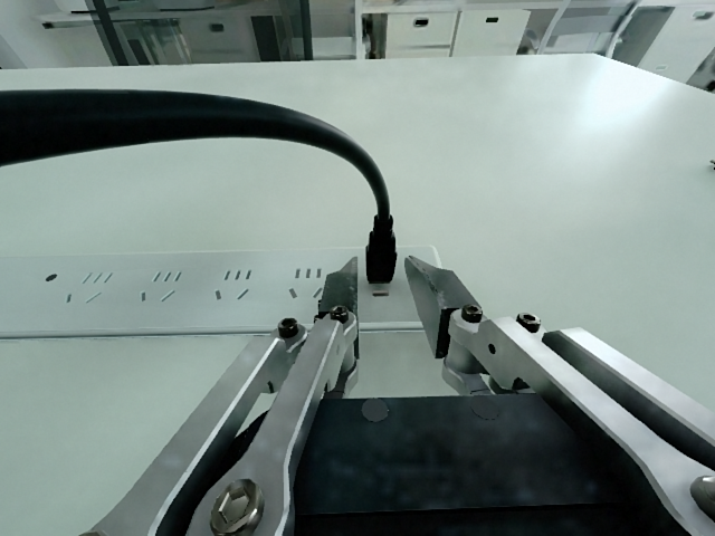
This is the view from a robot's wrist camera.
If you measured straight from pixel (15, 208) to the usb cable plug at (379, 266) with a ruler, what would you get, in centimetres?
30.3
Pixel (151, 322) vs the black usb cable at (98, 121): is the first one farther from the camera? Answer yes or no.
Yes.
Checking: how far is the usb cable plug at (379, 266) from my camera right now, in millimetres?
131
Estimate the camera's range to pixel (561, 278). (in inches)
5.9
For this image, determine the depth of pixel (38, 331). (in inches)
5.1
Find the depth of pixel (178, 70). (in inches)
19.8
